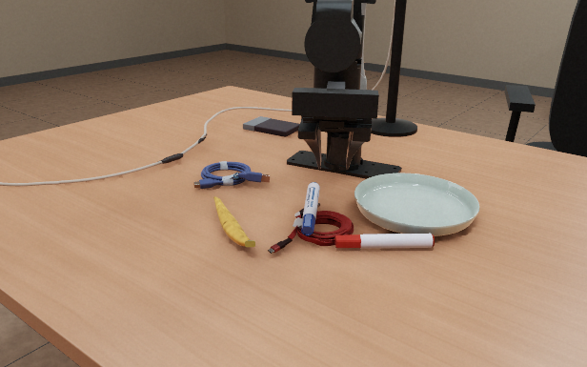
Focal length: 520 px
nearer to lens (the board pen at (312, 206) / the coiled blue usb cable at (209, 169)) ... The board pen.
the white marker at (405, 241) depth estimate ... 65.6 cm.
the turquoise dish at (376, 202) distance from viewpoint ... 77.9 cm.
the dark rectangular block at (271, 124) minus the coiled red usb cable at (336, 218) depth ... 40.2 cm.
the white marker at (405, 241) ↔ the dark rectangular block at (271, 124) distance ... 54.4 cm.
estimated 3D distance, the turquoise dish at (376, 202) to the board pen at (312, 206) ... 12.3 cm.
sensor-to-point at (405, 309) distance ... 54.9 cm.
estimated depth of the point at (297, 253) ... 65.4 cm.
